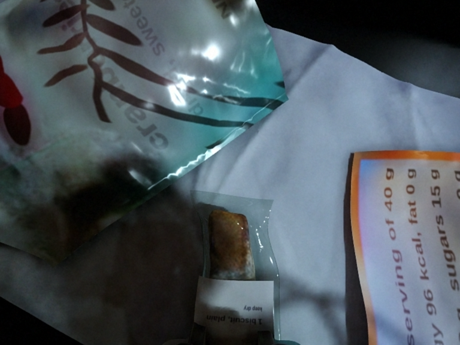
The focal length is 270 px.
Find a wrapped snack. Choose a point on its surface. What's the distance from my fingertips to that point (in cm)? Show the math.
Where the fingertips would meet: at (231, 325), depth ≈ 14.6 cm
Wrapped snack: at (250, 277), depth ≈ 12.7 cm
Forward = object depth - fingertip depth = 12.7 - 14.6 = -1.9 cm
Right of the fingertips ≈ 0.9 cm
Down from the fingertips ≈ -3.4 cm
Straight-line distance = √(forward² + right² + down²) = √((-1.9)² + 0.9² + (-3.4)²) = 4.0 cm
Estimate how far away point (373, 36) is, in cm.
19.8
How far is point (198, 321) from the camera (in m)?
0.125
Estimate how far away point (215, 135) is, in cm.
16.5
